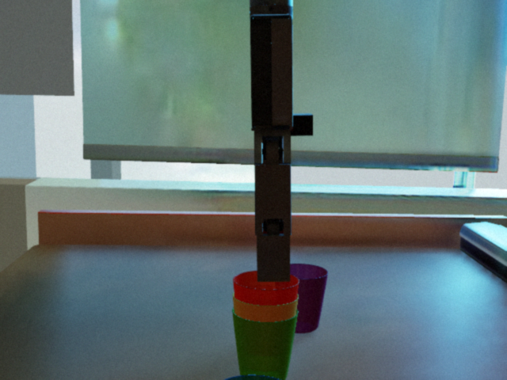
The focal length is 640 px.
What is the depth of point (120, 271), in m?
1.181
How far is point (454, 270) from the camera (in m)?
1.237
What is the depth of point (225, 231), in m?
1.400
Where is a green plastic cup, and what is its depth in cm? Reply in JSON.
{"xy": [265, 341], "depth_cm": 71.6}
